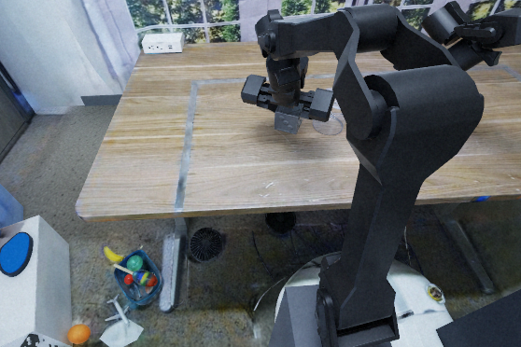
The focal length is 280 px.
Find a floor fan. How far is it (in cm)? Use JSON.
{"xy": [205, 251], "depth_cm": 132.2}
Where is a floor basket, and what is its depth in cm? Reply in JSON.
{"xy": [135, 265], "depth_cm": 122.9}
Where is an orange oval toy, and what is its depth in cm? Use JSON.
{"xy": [81, 332], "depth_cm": 107.3}
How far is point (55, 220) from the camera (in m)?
1.494
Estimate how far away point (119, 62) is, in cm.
110.3
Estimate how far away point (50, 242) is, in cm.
121.8
